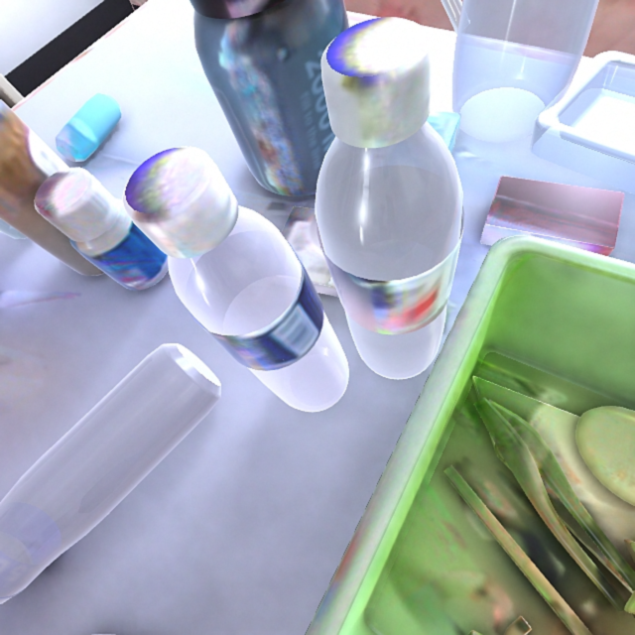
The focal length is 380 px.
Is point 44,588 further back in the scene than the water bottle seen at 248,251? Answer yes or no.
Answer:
Yes
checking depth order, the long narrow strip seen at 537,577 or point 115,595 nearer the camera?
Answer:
The long narrow strip seen at 537,577
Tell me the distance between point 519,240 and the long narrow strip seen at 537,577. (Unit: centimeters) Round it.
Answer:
19 cm
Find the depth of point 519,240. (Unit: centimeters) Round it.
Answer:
20 cm
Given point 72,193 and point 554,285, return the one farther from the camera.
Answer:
Point 72,193
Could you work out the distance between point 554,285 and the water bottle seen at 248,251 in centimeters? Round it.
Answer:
17 cm
